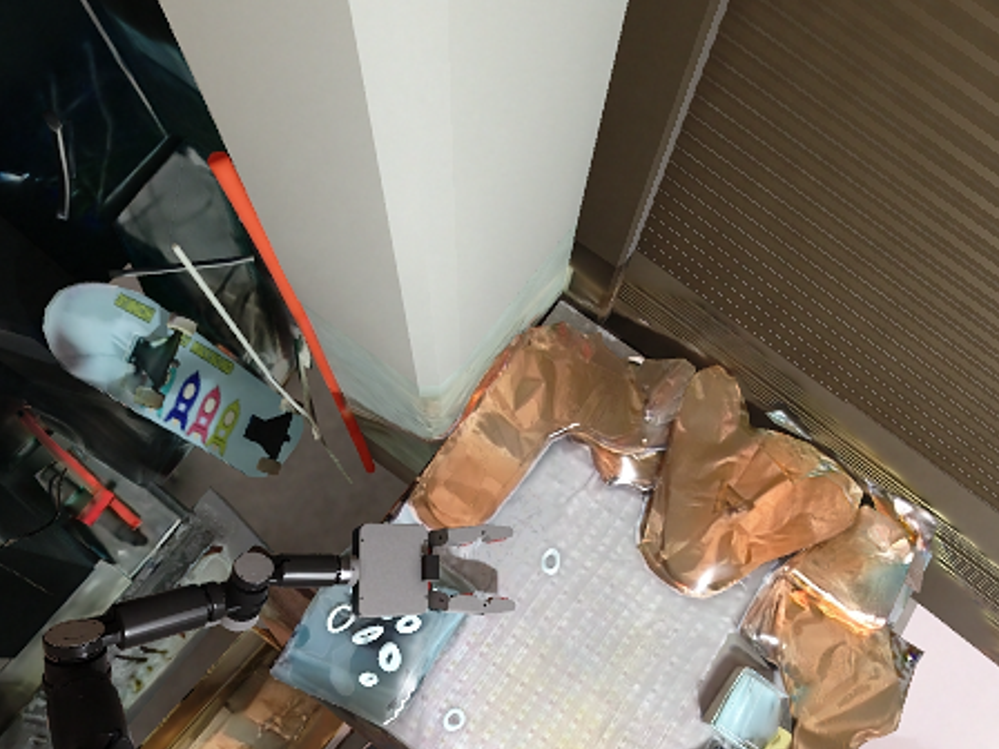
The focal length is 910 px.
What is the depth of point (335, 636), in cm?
153.2
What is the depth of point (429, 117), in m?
0.765
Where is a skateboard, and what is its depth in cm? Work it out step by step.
Position in the image: (168, 384)
Edges: (147, 418), (196, 332)
Apparent size = sqrt((196 - 147)^2 + (418 - 332)^2) = 99 px
True size: about 20.6 cm
Distance from the camera = focal length * true size / apparent size = 910 * 20.6 / 99 = 189.4 cm
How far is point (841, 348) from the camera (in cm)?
144.3
